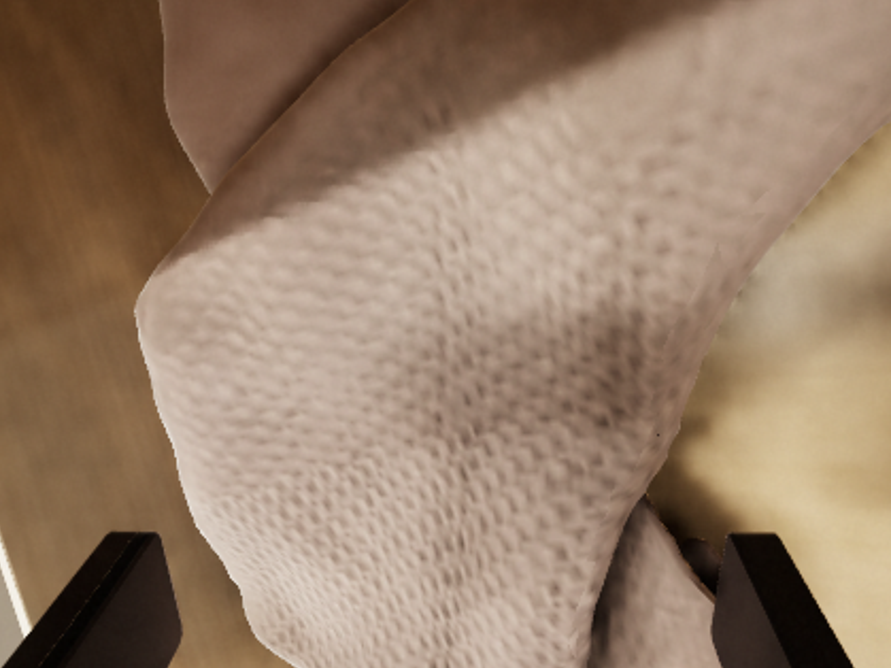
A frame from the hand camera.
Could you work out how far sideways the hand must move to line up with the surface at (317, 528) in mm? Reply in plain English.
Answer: I'd say 36 mm left.
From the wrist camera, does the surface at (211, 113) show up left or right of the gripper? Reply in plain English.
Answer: Left, judging by the image.
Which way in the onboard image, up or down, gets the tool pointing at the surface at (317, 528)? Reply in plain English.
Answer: Down, in the image.
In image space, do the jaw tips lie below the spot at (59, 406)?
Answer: Yes.
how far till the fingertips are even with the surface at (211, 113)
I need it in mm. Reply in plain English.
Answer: Looks like 76 mm.
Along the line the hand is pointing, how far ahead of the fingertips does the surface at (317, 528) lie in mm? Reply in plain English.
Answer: 38 mm along the approach axis.
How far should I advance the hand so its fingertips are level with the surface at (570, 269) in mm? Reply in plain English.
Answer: 12 mm in the pointing direction.
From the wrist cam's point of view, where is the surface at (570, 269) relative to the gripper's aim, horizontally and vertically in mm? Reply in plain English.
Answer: 20 mm right and 41 mm up.
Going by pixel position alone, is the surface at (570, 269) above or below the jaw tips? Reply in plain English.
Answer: The surface at (570, 269) appears above the jaw tips in the camera image.
